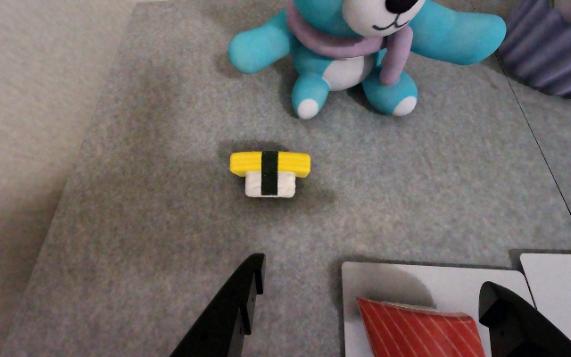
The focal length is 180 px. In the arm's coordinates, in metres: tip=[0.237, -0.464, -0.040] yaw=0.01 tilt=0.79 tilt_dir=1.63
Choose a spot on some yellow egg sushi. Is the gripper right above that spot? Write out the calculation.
Yellow egg sushi: pixel (279, 181)
Where the gripper would land: (306, 249)
Offset right in the image ≈ -0.014 m
Offset up in the image ≈ 0.033 m
Image right, in the arm's axes = (cos(yaw), sin(yaw)) = (cos(0.01), sin(0.01)) = (1.000, 0.010)
Image up, in the arm's axes = (-sin(yaw), cos(yaw)) = (-0.010, 1.000)
Move = offset right × image right + offset up × image up = -0.014 × (1.000, 0.010) + 0.033 × (-0.010, 1.000) = (-0.014, 0.033) m
New position = tip + move = (0.237, -0.464) + (-0.014, 0.033) = (0.223, -0.431) m
Length of the move = √((-0.014)² + 0.033²) = 0.036 m
Lined up (within 0.02 m)? 0.036 ≥ 0.02, so no
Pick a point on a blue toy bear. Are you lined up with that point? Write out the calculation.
Blue toy bear: pixel (324, 27)
Where the gripper would land: (306, 249)
Offset right in the image ≈ 0.008 m
Offset up in the image ≈ 0.095 m
Image right, in the arm's axes = (cos(yaw), sin(yaw)) = (cos(0.01), sin(0.01)) = (1.000, 0.010)
Image up, in the arm's axes = (-sin(yaw), cos(yaw)) = (-0.010, 1.000)
Move = offset right × image right + offset up × image up = 0.008 × (1.000, 0.010) + 0.095 × (-0.010, 1.000) = (0.007, 0.095) m
New position = tip + move = (0.237, -0.464) + (0.007, 0.095) = (0.244, -0.369) m
Length of the move = √(0.007² + 0.095²) = 0.095 m
Lined up (within 0.02 m)? 0.095 ≥ 0.02, so no
